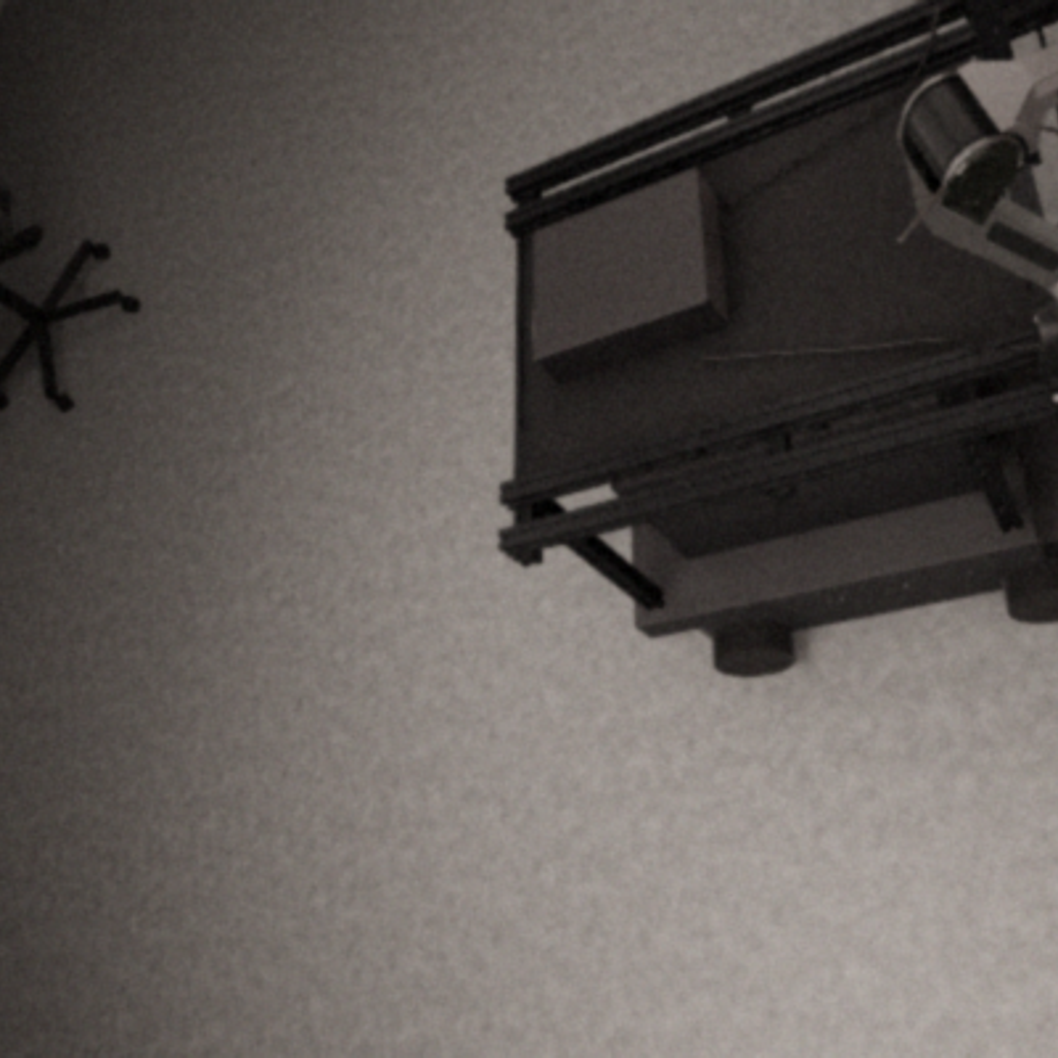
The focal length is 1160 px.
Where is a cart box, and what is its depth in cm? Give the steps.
Location: (601, 284)
Endpoints: (534, 306), (721, 244)
Size in the image = √((721 − 534)² + (306 − 244)²) = 197 px
Physical size ≈ 27.0 cm
Depth = focal length × physical size ÷ size in the image = 1160 × 27.0 ÷ 197 = 159.0 cm
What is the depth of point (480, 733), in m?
2.317
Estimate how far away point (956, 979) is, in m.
1.709
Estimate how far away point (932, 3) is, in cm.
155.0
